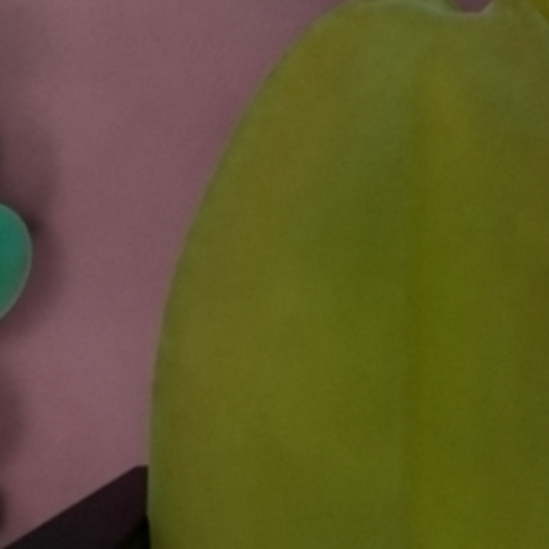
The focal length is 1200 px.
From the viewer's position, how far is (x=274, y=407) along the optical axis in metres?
0.087

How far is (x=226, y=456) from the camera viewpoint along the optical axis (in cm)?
8.9

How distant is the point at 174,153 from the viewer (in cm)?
16.1

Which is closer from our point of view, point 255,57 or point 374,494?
point 374,494

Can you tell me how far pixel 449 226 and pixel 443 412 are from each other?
0.53 inches

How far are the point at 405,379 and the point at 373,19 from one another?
0.026 meters

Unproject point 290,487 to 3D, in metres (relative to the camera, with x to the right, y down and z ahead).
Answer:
(0.001, 0.016, 0.089)

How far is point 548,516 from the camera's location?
80 mm

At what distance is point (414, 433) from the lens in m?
0.087

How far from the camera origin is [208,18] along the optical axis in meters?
0.155

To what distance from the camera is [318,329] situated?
3.37 inches

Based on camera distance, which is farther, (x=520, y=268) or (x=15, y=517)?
(x=15, y=517)

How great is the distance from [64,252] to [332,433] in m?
0.087

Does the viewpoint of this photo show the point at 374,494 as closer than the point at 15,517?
Yes

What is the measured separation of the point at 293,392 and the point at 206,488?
11mm

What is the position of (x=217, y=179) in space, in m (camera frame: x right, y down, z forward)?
(-0.004, -0.007, 0.088)

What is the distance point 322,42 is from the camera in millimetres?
86
